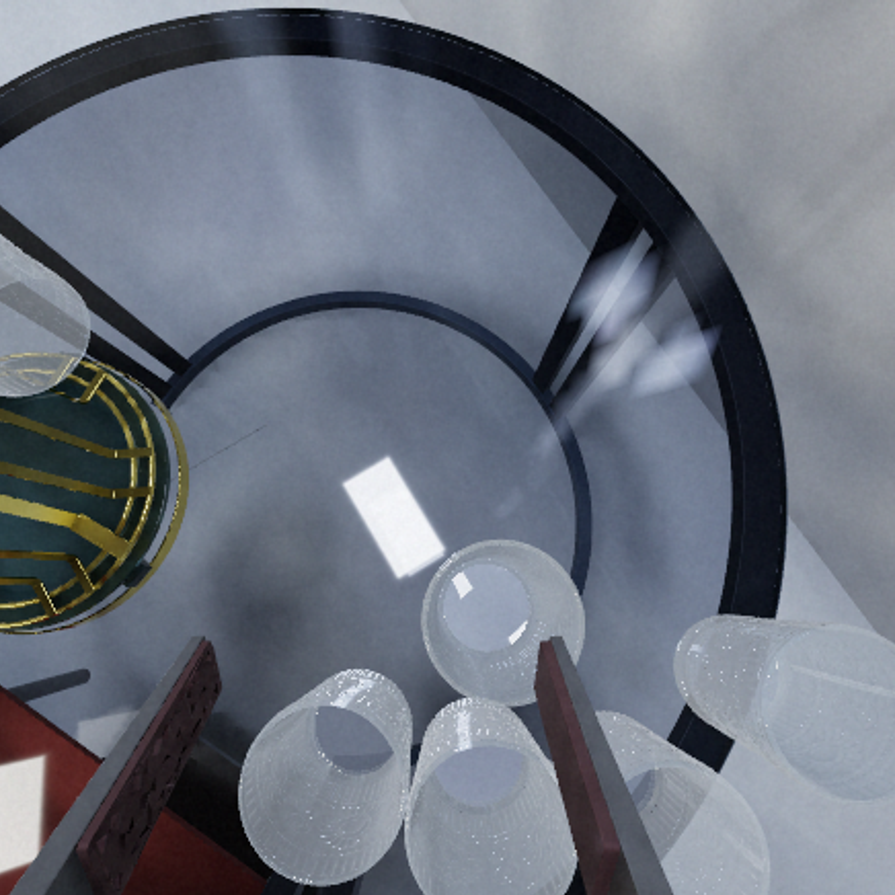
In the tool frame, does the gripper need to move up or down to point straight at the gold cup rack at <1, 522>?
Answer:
Down
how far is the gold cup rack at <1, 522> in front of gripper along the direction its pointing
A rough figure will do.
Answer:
Approximately 0.18 m
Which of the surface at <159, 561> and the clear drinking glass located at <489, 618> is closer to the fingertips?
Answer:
The clear drinking glass located at <489, 618>
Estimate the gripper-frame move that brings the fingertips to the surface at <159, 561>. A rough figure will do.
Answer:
Left 0.17 m / down 0.08 m / forward 0.17 m
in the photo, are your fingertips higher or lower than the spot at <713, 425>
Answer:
Lower
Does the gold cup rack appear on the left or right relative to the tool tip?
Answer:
Left
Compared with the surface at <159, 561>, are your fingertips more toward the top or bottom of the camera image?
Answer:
Bottom
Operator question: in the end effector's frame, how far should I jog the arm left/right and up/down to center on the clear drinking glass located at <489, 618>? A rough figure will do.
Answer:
Right 0.06 m / down 0.10 m
